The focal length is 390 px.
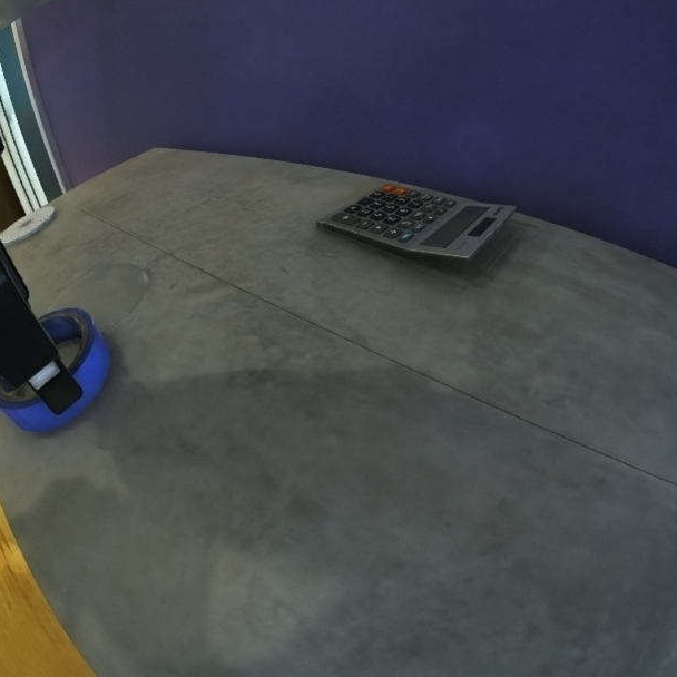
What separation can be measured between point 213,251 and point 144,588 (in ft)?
0.860

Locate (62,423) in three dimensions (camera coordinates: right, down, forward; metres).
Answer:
(-0.168, 0.056, 0.192)

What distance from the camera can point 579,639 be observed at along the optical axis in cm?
10.1

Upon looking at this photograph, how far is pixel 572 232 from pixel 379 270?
189 mm

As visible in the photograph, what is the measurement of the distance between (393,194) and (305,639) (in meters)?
0.341

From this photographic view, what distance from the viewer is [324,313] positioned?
9.73 inches

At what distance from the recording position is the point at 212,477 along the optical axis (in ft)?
0.562

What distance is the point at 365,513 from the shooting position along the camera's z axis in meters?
0.156

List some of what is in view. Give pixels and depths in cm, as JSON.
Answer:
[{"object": "white round coaster", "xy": [40, 219], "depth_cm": 42.4}, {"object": "grey calculator", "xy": [453, 242], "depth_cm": 25.8}]

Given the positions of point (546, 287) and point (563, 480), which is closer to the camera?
point (563, 480)

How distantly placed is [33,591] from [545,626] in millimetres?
1215

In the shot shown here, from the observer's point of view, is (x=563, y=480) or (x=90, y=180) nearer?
(x=563, y=480)

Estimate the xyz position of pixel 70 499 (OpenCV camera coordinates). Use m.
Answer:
(-0.139, 0.089, 0.159)

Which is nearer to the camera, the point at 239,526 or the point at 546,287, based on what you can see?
the point at 239,526

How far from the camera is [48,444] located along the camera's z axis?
0.597 feet

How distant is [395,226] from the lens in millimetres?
295

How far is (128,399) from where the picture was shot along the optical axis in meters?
0.206

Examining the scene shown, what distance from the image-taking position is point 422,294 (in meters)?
0.253
